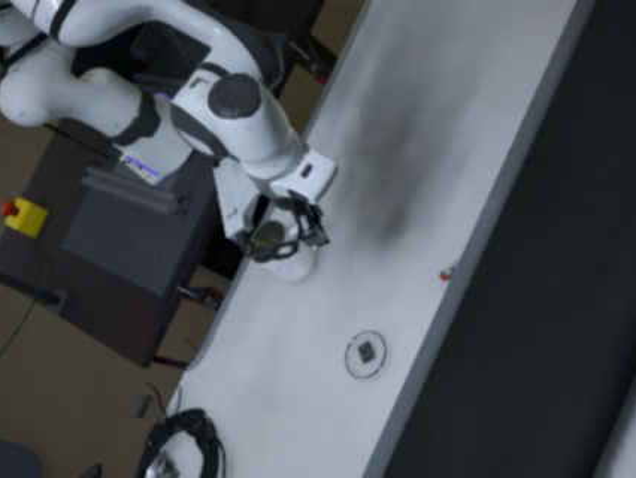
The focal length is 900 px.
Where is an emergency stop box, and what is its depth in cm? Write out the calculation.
Location: (24, 212)
Endpoints: (1, 205), (41, 225)
Size in the image = √((41 − 1)² + (225 − 205)²) = 45 px
Actual size ≈ 10.4 cm
Depth = focal length × actual size / size in the image = 900 × 10.4 / 45 = 208.0 cm
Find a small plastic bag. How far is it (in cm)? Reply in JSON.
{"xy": [164, 463], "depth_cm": 166.9}
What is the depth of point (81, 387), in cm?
318.3
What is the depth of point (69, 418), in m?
3.159
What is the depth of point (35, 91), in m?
1.556
